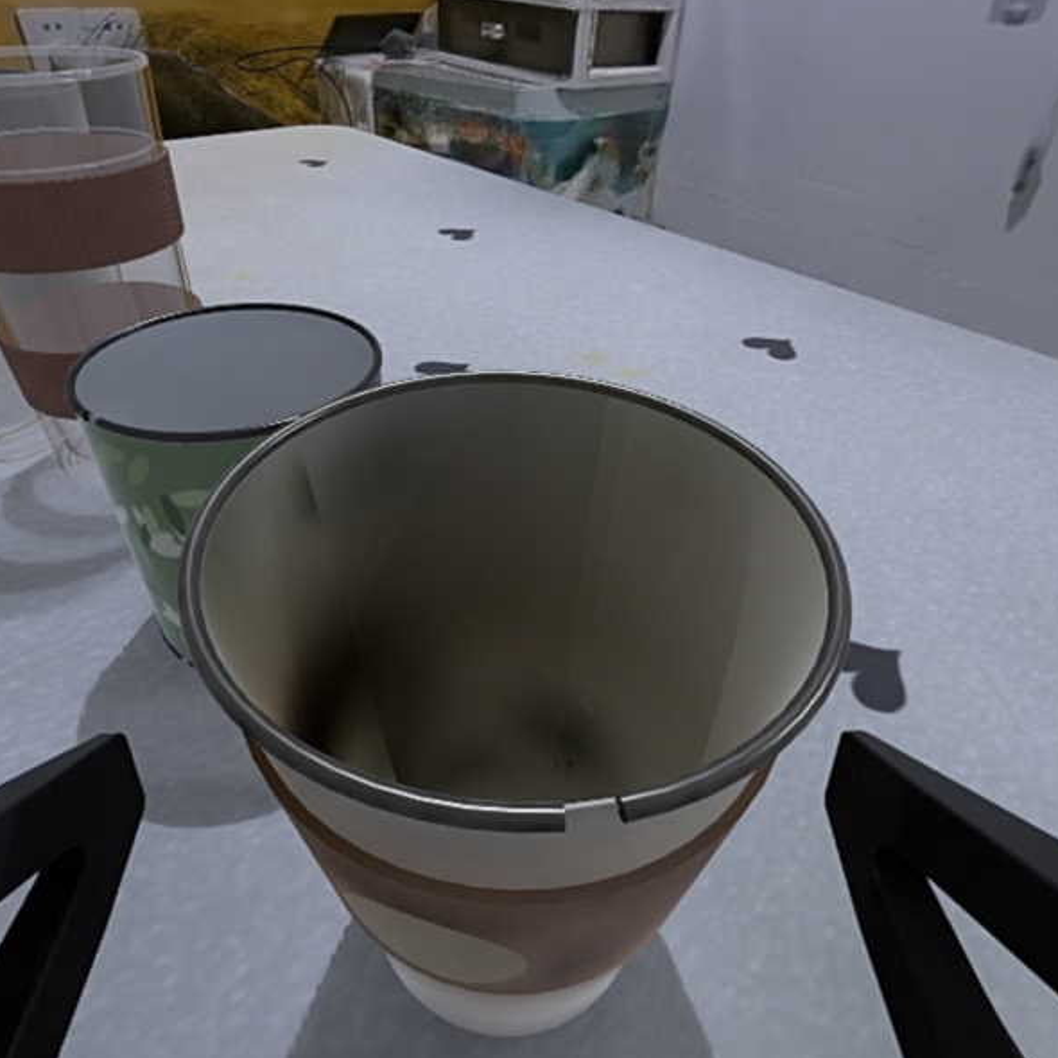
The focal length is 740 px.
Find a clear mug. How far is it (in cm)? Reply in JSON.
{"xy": [33, 133], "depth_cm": 19.7}
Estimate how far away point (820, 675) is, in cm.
7.6
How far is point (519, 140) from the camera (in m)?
1.069
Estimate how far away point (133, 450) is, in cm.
15.8
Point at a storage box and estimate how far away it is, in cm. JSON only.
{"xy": [461, 83], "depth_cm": 104.1}
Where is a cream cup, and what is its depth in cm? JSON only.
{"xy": [520, 619], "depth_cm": 15.5}
